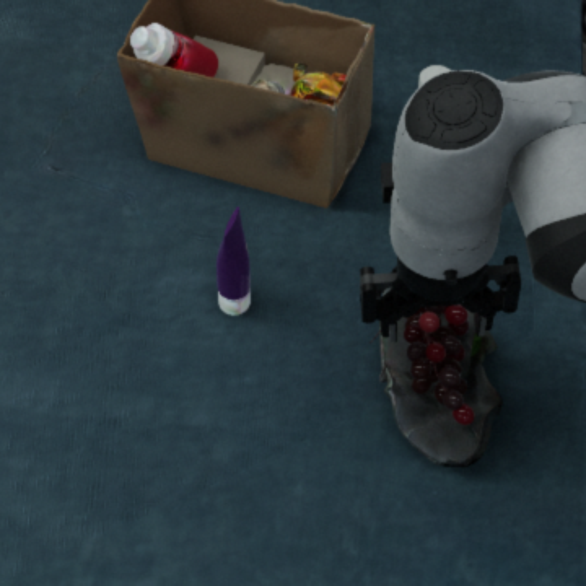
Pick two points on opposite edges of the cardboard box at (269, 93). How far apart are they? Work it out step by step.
Real size: about 28.6 cm
Edge pixels: (117, 52), (370, 121)
Apparent size = sqrt((370 - 117)^2 + (121 - 52)^2) = 262 px
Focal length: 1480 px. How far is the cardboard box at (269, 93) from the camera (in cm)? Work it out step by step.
Depth = focal length * real size / apparent size = 1480 * 28.6 / 262 = 161.6 cm
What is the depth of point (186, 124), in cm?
154.5
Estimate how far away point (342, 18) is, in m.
1.524
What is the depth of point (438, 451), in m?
1.377
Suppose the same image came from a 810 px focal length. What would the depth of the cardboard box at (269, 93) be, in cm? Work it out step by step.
Depth = focal length * real size / apparent size = 810 * 28.6 / 262 = 88.4 cm
